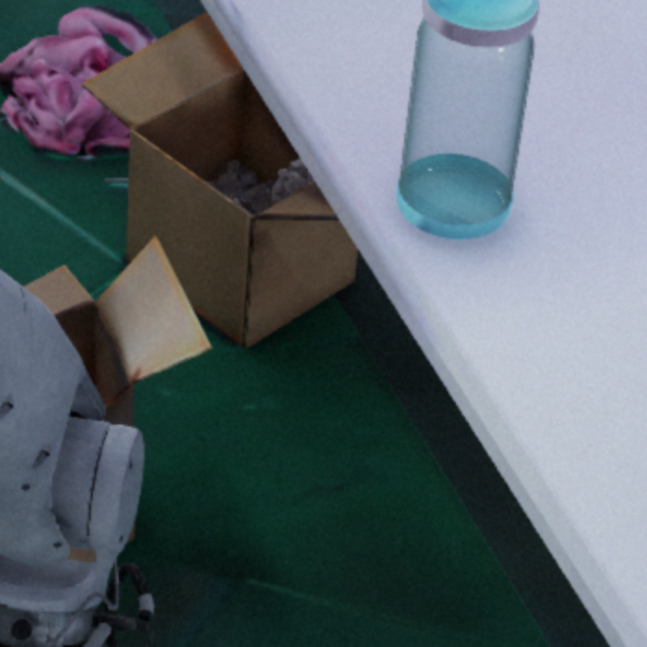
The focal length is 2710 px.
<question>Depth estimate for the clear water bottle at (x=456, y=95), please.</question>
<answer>1.53m</answer>
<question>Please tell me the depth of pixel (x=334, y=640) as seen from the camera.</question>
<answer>2.00m</answer>
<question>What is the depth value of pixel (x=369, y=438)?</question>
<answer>2.16m</answer>
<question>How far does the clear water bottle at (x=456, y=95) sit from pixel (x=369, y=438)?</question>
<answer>0.67m</answer>
